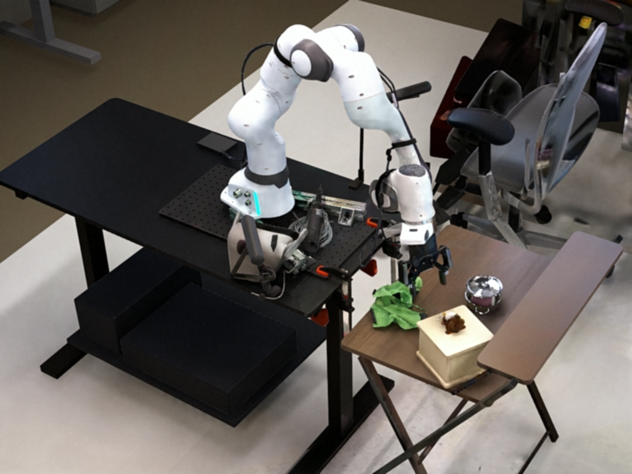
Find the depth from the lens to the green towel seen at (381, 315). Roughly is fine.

around 11 ft

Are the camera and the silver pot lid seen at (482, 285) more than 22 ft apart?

no

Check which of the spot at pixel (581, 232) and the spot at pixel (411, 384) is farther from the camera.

the spot at pixel (411, 384)

